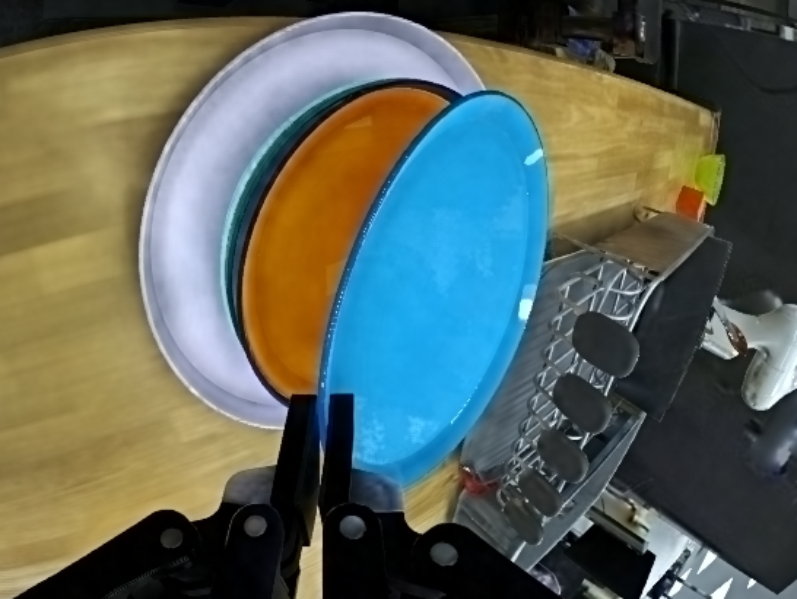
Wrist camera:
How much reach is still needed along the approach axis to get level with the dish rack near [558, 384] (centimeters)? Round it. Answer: Something like 15cm.
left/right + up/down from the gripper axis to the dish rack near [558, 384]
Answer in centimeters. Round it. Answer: Shift 17cm to the right and 13cm down.
